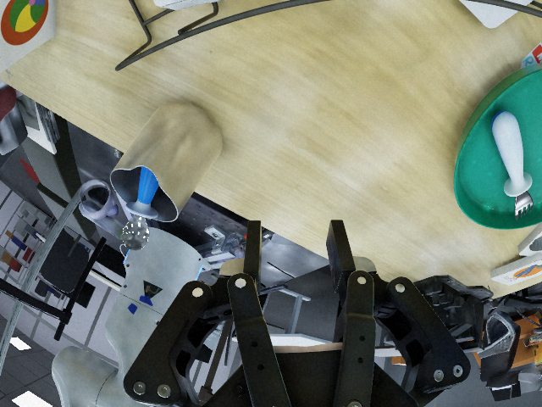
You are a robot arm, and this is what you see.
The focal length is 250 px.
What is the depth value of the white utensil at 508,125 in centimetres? 11.2
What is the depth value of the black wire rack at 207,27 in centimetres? 10.0
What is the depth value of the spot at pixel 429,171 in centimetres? 19.4
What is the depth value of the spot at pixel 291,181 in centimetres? 25.5
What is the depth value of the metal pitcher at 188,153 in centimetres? 19.0
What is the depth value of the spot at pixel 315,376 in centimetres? 7.3
